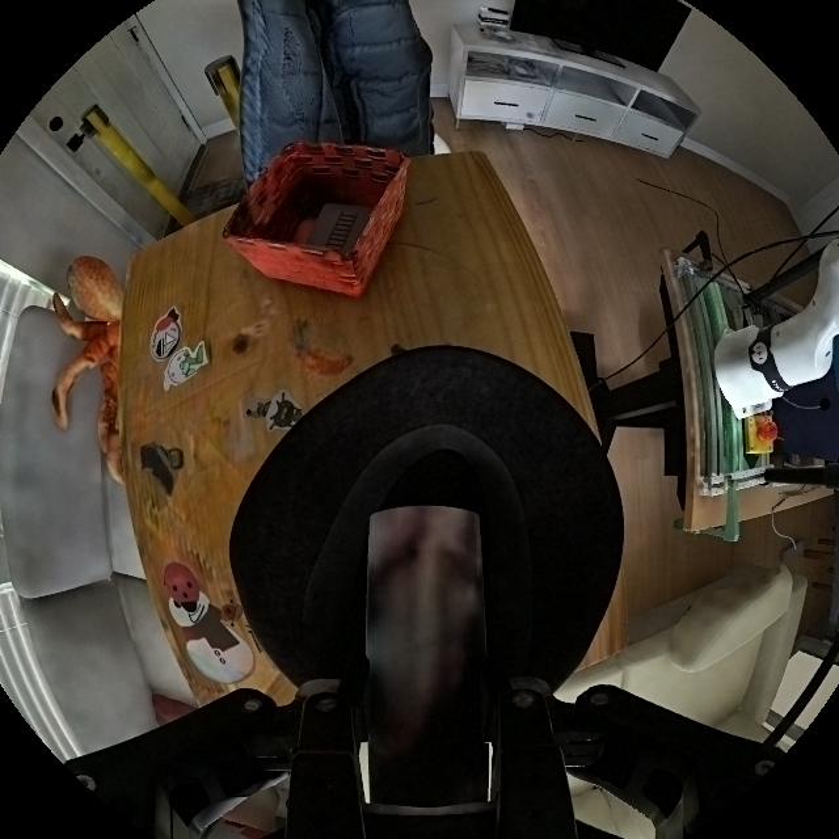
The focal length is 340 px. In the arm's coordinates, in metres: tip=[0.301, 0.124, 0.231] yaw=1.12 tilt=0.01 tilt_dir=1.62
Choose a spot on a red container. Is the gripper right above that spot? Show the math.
Red container: pixel (286, 171)
Where the gripper would land: (419, 553)
Gap right in the image ≈ -0.133 m
Gap up in the image ≈ 0.355 m
Image right, in the arm's axes = (cos(yaw), sin(yaw)) = (cos(1.12), sin(1.12)) = (0.436, 0.900)
Image up, in the arm's axes = (-sin(yaw), cos(yaw)) = (-0.900, 0.436)
Move = gap right × image right + gap up × image up = -0.133 × (0.436, 0.900) + 0.355 × (-0.900, 0.436) = (-0.377, 0.035) m
Target = tip + move = (0.301, 0.124) + (-0.377, 0.035) = (-0.076, 0.159) m
Length of the move = √((-0.377)² + 0.035²) = 0.379 m
Lined up (within 0.02 m)? 0.379 ≥ 0.02, so no
